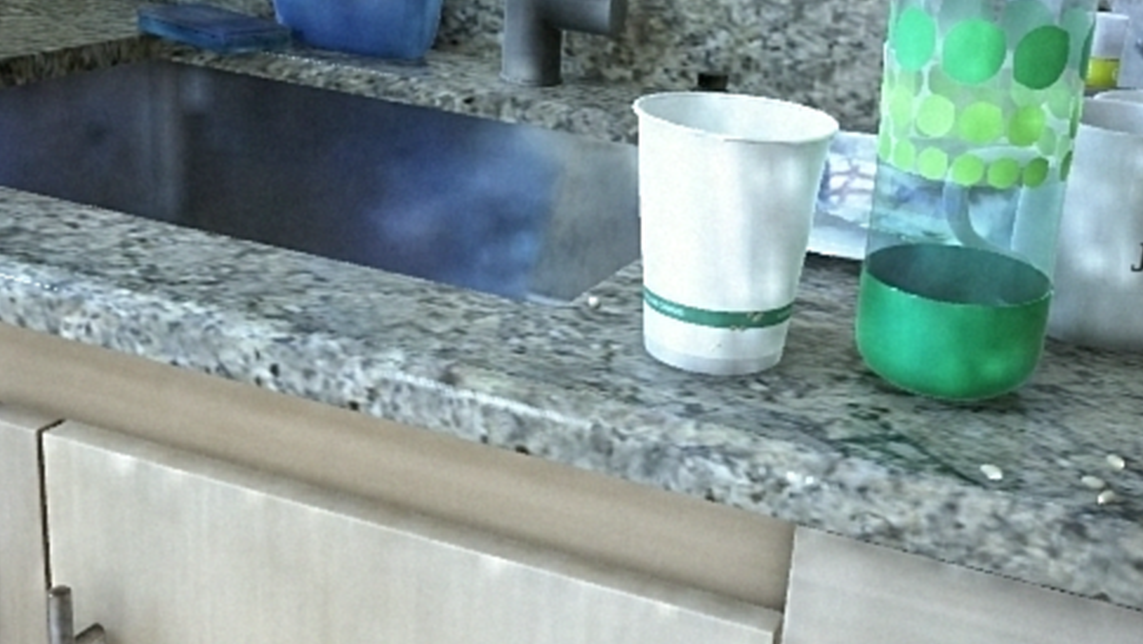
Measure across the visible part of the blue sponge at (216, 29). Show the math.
Actual size ≈ 12.6 cm
Endpoints: (136, 9), (286, 47)
Apparent size = sqrt((286 - 136)^2 + (47 - 9)^2) = 155 px
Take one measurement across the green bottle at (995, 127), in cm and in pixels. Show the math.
Actual size ≈ 7.9 cm
Endpoints: (881, 112), (1074, 138)
Apparent size = sqrt((1074 - 881)^2 + (138 - 112)^2) = 195 px
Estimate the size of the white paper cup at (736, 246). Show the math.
Actual size ≈ 13.0 cm
Endpoints: (736, 94), (736, 374)
Apparent size = 374 - 94 = 280 px
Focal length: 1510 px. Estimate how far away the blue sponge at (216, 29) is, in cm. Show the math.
Distance from the camera = focal length * actual size / apparent size = 1510 * 12.6 / 155 = 122.7 cm
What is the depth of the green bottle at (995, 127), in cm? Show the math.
Distance from the camera = focal length * actual size / apparent size = 1510 * 7.9 / 195 = 61.2 cm
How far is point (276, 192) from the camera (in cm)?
124.0
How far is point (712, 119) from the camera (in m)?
0.69
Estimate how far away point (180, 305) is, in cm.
67.4
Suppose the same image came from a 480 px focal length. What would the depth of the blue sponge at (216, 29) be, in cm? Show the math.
Distance from the camera = focal length * actual size / apparent size = 480 * 12.6 / 155 = 39.0 cm
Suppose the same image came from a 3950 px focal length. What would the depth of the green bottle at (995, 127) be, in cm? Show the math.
Distance from the camera = focal length * actual size / apparent size = 3950 * 7.9 / 195 = 160.0 cm
